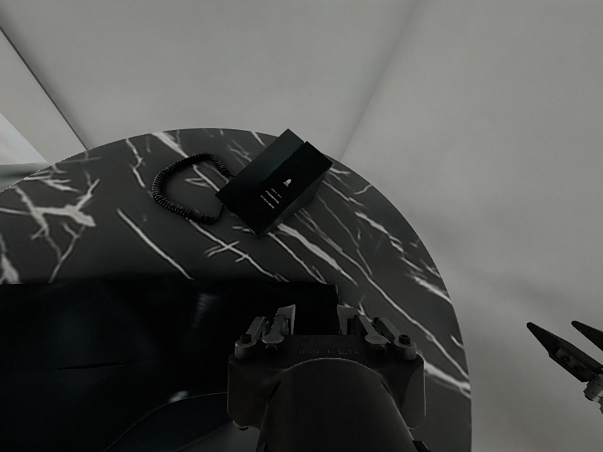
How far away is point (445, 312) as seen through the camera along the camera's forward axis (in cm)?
41.6

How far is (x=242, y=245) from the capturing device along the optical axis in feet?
1.305

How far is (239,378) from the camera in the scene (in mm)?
97

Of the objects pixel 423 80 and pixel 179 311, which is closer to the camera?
pixel 179 311

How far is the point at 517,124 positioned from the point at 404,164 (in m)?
0.314

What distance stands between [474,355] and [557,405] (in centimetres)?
16.9

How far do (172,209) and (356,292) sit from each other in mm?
355

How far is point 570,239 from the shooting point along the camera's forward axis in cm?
42.0

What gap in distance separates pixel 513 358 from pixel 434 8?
934mm

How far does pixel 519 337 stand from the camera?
52.2 cm

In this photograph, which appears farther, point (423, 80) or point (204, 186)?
point (423, 80)

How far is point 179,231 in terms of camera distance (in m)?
0.387

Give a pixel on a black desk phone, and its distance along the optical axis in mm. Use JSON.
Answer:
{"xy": [260, 219], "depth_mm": 393}

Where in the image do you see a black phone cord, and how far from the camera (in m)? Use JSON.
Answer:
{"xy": [204, 156], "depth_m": 0.465}

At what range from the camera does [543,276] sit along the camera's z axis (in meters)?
0.466

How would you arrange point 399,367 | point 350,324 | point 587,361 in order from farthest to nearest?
1. point 587,361
2. point 350,324
3. point 399,367

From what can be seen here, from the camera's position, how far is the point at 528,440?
53.8 cm

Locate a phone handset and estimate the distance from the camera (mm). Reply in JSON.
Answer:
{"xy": [261, 170], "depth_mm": 414}

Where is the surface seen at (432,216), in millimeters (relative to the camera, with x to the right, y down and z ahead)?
(414, -31, 691)

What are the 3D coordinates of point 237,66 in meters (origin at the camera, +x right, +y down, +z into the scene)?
(-0.177, -0.447, 0.628)
